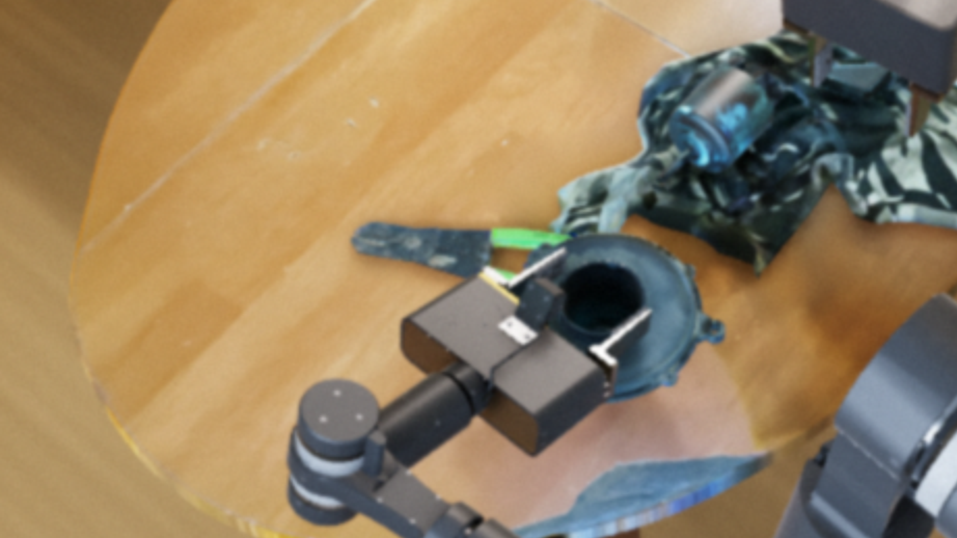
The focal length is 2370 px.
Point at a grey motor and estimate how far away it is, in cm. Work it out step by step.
Location: (696, 125)
Opposite edges: (658, 181), (769, 70)
Size in pixels = √((769 − 658)² + (181 − 70)²) = 157 px
True size ≈ 13.8 cm
Depth = focal length × true size / size in pixels = 2370 × 13.8 / 157 = 208.3 cm
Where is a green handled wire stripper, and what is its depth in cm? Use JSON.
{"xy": [468, 254], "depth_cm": 199.6}
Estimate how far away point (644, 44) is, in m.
2.138
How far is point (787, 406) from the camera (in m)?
1.894
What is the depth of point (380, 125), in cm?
210.1
